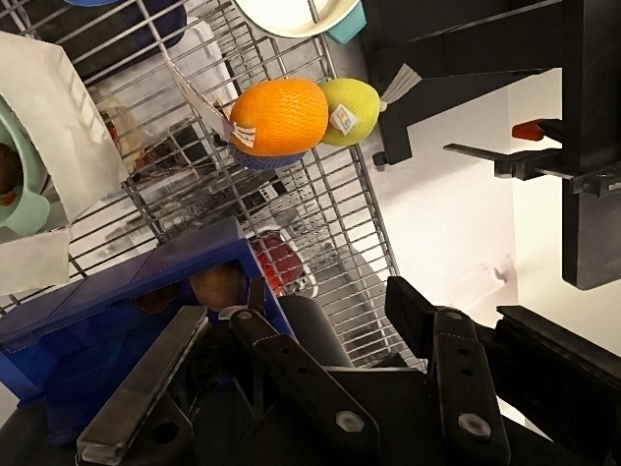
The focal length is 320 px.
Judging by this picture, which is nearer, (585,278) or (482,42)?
(585,278)

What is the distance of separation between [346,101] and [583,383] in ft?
0.762

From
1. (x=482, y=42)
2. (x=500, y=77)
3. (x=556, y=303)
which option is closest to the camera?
(x=482, y=42)

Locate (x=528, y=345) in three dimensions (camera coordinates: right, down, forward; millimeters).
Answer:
(65, 35, 117)

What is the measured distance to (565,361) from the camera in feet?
0.357

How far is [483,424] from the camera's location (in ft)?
0.242

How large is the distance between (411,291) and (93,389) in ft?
1.229

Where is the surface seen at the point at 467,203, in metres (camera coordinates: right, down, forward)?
(0.552, -0.120, 1.335)

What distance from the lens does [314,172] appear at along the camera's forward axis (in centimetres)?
113.3

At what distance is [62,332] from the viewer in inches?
14.65

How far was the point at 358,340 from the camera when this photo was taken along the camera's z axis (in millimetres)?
864

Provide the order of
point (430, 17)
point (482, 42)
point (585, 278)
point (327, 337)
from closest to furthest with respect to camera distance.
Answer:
point (327, 337) < point (585, 278) < point (482, 42) < point (430, 17)

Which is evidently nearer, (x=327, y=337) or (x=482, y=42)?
(x=327, y=337)

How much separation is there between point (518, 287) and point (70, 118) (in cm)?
174.7

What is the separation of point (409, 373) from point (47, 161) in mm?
243

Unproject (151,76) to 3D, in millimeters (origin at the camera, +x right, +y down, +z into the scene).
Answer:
(-357, -344, 622)

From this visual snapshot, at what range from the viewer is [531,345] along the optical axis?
11.6 cm

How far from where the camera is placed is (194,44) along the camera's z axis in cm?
62.2

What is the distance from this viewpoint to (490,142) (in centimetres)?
124.9

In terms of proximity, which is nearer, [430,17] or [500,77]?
[430,17]

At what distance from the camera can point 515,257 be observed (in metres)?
1.502

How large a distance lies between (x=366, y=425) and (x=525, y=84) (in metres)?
1.407

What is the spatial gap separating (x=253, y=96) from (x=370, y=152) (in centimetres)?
97.2
